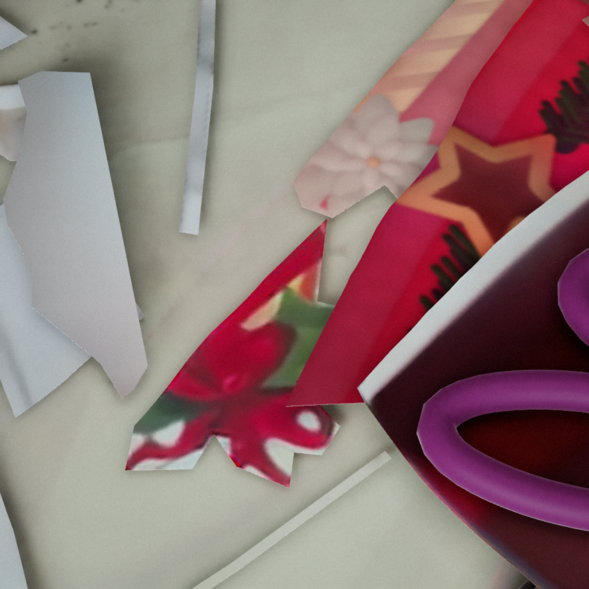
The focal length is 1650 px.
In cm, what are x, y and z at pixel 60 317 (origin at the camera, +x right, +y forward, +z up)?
(-6.0, 42.2, -0.6)

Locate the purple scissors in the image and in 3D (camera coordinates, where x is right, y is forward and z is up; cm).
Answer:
(505,492), at (4.7, 36.9, -4.4)

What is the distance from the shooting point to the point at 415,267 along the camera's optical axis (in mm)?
421

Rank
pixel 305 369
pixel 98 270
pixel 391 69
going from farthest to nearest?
pixel 391 69 → pixel 98 270 → pixel 305 369

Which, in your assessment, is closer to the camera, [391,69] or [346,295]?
[346,295]

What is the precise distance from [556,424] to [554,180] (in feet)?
0.253

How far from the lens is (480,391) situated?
382 mm

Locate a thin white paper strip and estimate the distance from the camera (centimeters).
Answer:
[196,165], 45.5 centimeters

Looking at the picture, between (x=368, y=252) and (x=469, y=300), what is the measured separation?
31mm

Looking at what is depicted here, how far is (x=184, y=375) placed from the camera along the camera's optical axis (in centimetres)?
41.8

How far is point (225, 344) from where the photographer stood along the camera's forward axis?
0.423 m

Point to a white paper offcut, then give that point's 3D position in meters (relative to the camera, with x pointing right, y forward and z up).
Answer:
[81,266], at (-0.056, 0.431, 0.007)

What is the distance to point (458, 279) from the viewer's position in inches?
16.49

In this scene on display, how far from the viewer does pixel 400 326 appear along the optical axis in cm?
41.1

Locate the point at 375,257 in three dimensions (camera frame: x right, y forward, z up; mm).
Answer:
(21, 423, 10)

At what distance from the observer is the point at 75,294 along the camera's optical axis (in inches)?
16.77

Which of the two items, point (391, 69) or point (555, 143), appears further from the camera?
point (391, 69)

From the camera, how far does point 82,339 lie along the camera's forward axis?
0.419m

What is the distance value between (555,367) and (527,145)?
73mm
